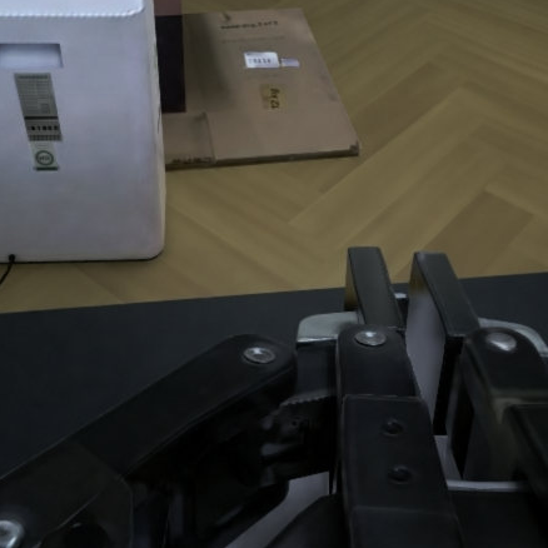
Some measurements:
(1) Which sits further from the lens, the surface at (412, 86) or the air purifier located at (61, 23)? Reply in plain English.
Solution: Of the air purifier located at (61, 23) and the surface at (412, 86), the camera is farther from the surface at (412, 86).
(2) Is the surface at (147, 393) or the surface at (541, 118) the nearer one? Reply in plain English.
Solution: In the comparison between the surface at (147, 393) and the surface at (541, 118), the closer to the camera is the surface at (147, 393).
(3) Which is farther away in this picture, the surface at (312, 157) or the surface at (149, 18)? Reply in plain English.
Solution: Between the surface at (312, 157) and the surface at (149, 18), the more distant from the lens is the surface at (312, 157).
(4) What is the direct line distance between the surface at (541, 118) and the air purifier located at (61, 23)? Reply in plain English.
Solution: The distance from the surface at (541, 118) to the air purifier located at (61, 23) is 3.9 ft.
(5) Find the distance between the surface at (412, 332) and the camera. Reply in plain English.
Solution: The camera is separated from the surface at (412, 332) by 0.5 ft.
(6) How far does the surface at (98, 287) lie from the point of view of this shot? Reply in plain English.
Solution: The camera is separated from the surface at (98, 287) by 4.6 ft.
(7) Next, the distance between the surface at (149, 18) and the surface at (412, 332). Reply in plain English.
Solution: From the surface at (149, 18) to the surface at (412, 332) it is 3.7 ft.
